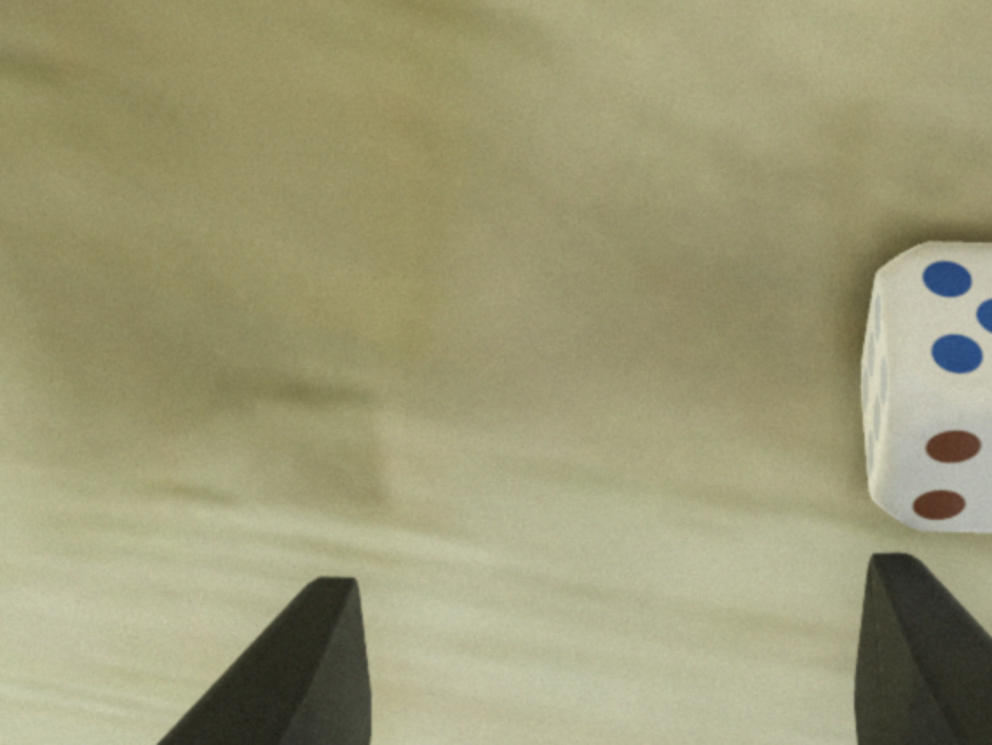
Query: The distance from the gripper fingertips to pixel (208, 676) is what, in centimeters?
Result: Around 5.3cm to pixel (208, 676).
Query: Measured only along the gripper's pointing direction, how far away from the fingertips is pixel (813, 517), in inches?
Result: Pixel (813, 517): 0.5in.
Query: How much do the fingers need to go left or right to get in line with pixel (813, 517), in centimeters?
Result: 1.6cm to the right to line up with pixel (813, 517).
